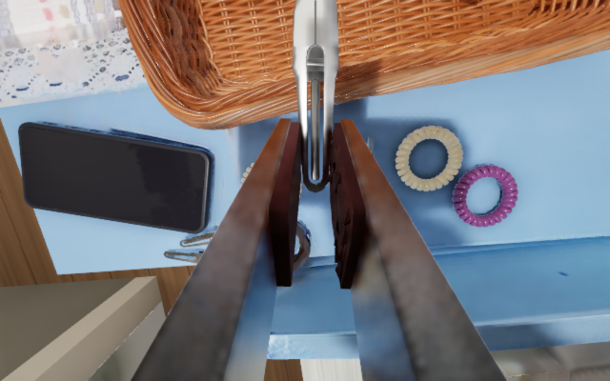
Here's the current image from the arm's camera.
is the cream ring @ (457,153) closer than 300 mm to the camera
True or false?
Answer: true
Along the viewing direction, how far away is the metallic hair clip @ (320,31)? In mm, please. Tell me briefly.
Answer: I'd say 63 mm.
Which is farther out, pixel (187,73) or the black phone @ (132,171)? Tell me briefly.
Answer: The black phone @ (132,171) is further away.
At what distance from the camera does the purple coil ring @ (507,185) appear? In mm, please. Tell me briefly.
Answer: About 192 mm from the camera.
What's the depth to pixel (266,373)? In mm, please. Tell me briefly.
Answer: The camera is 1188 mm from pixel (266,373).
